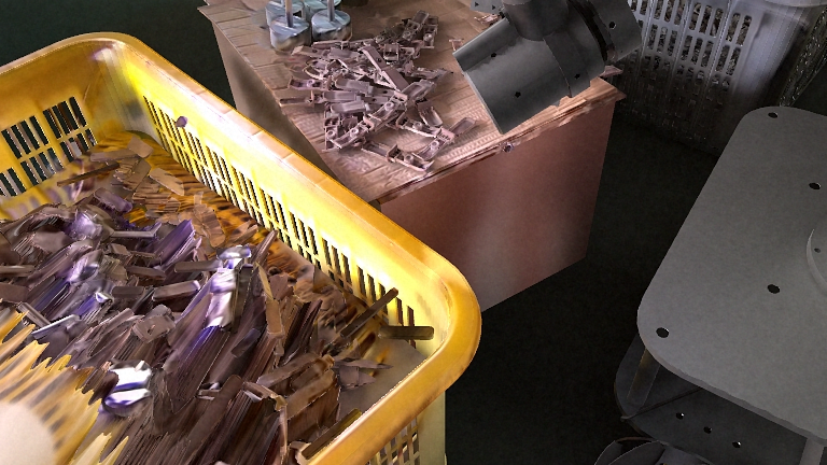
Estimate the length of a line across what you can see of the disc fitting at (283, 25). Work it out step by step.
Physical size ≈ 5.8 cm
Edges: (270, 25), (309, 25)
Apparent size = 309 - 270 = 39 px
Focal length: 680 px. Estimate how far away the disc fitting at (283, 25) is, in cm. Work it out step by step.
Distance from the camera = focal length · physical size / apparent size = 680 · 5.8 / 39 = 101.1 cm
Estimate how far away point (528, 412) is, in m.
0.97
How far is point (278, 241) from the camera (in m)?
0.94
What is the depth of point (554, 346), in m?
1.05
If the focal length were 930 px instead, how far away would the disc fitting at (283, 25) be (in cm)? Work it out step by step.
Distance from the camera = focal length · physical size / apparent size = 930 · 5.8 / 39 = 138.3 cm
